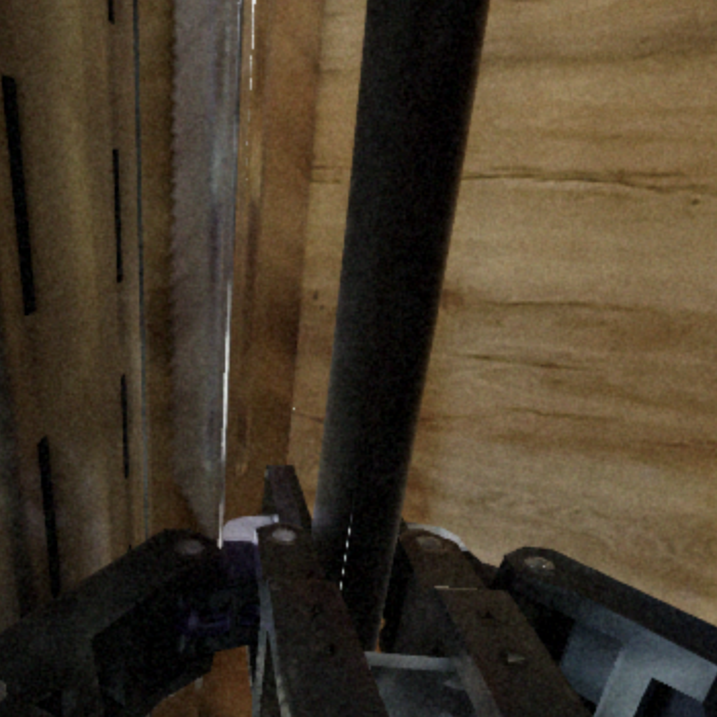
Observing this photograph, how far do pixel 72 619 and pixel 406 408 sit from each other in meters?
0.062

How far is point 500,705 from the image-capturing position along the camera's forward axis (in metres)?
0.077

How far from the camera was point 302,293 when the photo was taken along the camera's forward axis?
92.0cm

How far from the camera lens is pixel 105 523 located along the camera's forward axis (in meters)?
0.129

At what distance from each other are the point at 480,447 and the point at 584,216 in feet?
0.970

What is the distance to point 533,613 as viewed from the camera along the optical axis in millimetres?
120

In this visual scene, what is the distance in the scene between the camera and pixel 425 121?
9.5 cm

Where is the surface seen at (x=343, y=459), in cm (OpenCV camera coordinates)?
(-0.4, 1.8, 11.0)

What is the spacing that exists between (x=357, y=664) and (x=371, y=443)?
3.7 centimetres

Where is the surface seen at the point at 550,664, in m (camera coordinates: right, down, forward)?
(0.025, 0.042, 0.087)

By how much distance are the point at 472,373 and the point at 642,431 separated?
0.206 meters

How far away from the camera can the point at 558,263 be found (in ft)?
2.794

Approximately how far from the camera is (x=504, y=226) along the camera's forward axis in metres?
0.855

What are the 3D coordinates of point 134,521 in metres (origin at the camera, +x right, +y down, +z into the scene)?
(-0.064, 0.046, 0.164)

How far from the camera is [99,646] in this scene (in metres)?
0.081

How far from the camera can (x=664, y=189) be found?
0.819m

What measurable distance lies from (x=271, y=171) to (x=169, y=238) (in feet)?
1.800
